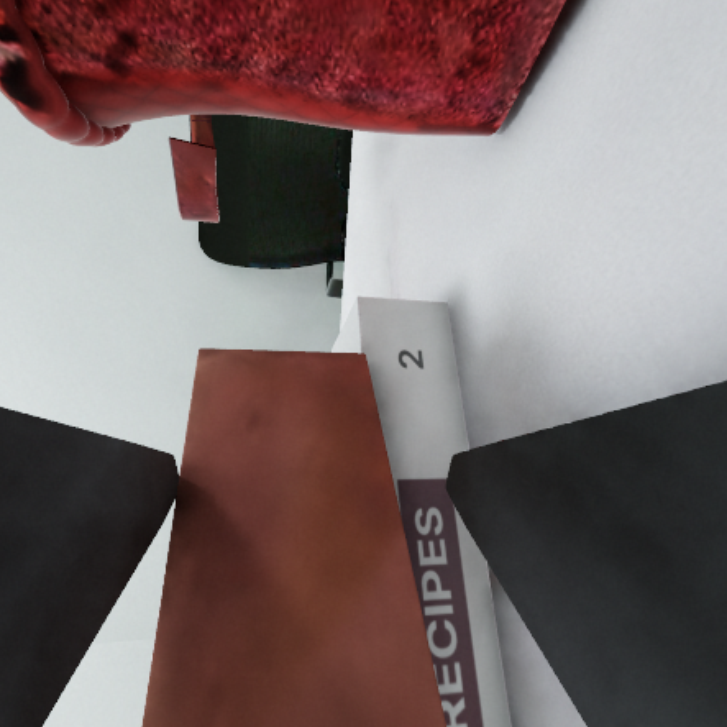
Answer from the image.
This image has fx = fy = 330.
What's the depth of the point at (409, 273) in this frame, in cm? Around 21 cm
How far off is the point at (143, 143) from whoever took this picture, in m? Around 0.89 m
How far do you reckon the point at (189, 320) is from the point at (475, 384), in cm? Around 103 cm
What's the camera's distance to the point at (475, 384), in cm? Around 14 cm
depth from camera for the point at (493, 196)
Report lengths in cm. Around 14 cm
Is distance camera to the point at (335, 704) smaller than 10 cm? Yep
